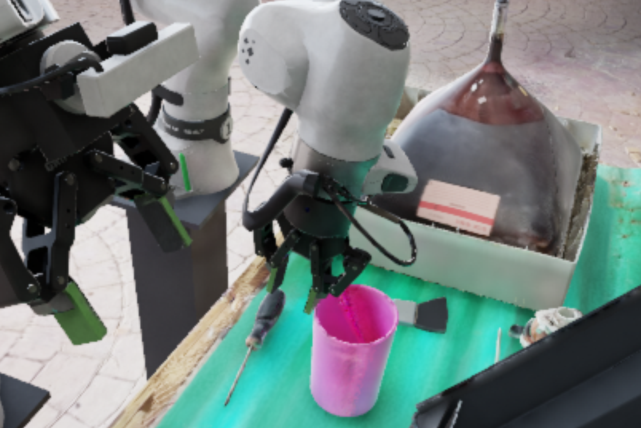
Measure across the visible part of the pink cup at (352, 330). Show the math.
Real span ≈ 16.4 cm
Edges: (330, 412), (364, 286)
Apparent span = √((364 − 330)² + (412 − 286)²) = 131 px
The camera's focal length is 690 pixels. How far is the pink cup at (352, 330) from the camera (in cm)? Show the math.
Distance from the camera = focal length × real span / apparent span = 690 × 16.4 / 131 = 86.4 cm
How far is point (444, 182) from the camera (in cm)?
107.0
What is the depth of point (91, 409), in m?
1.778
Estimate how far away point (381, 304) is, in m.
0.878
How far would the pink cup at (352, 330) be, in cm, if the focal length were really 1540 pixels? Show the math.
Distance from the camera = focal length × real span / apparent span = 1540 × 16.4 / 131 = 192.8 cm
